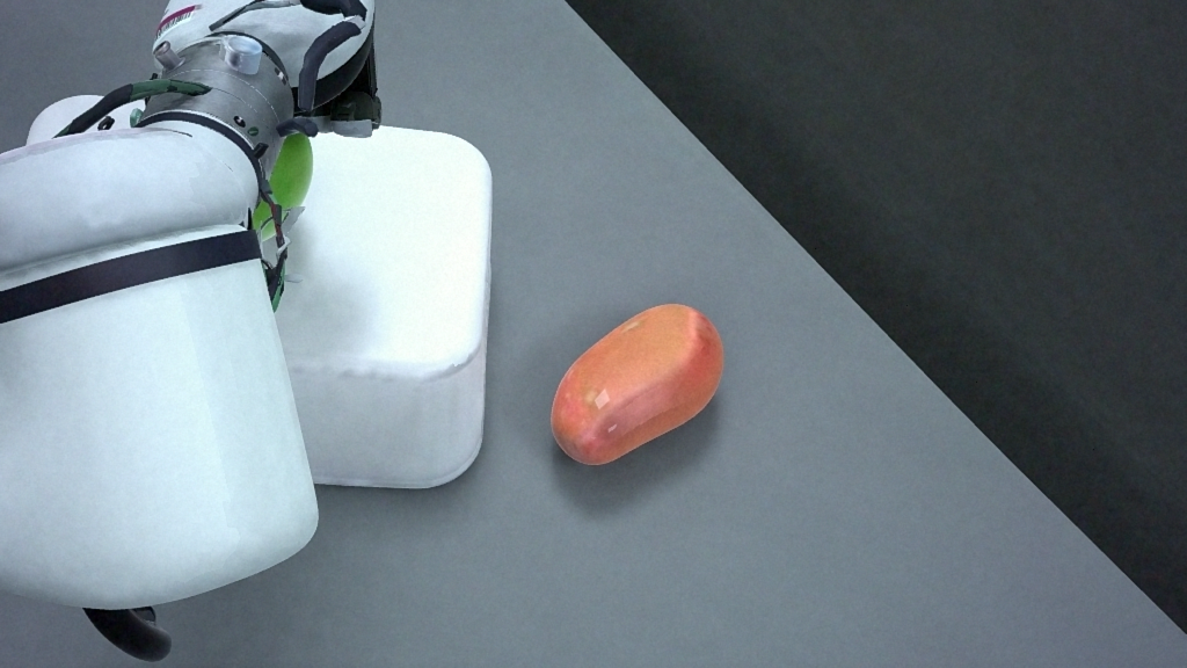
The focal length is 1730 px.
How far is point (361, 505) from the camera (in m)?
0.962
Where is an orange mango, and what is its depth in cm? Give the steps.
Position in the image: (624, 391)
Edge pixels: (604, 337), (667, 432)
Size in the image = √((667 − 604)² + (432 − 337)²) = 114 px
True size ≈ 6.6 cm
Depth = focal length × true size / size in the image = 1730 × 6.6 / 114 = 100.2 cm
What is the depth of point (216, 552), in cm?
38.3
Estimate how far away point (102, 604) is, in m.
0.386
